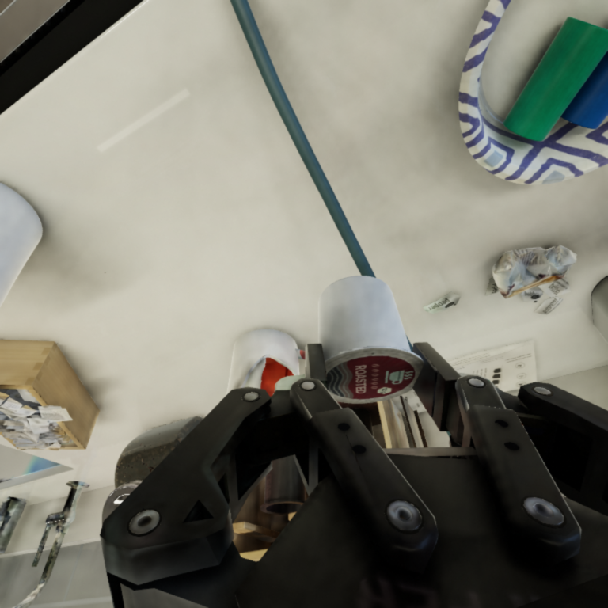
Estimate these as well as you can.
Q: The crumpled wrapper near x=524, y=265 — depth? Report lengths in mm.
A: ~341 mm
Q: How much distance lies between the crumpled wrapper near x=524, y=265 and the green block near x=571, y=58, point to point? Report lengths in mm.
A: ~180 mm
Q: Which is farther from the spot the photo was taken from, the sachet near x=449, y=302 or the cable near x=248, y=29?
A: the sachet
Q: Note to self: check how much farther the point at x=93, y=577 is from the camera than the green block near x=571, y=58. Report lengths in mm.
A: ~507 mm
Q: Estimate the true distance between the point at x=465, y=499 and the point at x=337, y=499. Report lengths in mm.
A: ~27 mm
Q: What's the additional depth of the point at x=537, y=442 compared with the point at x=505, y=419? Report lengths in mm.
A: ~21 mm
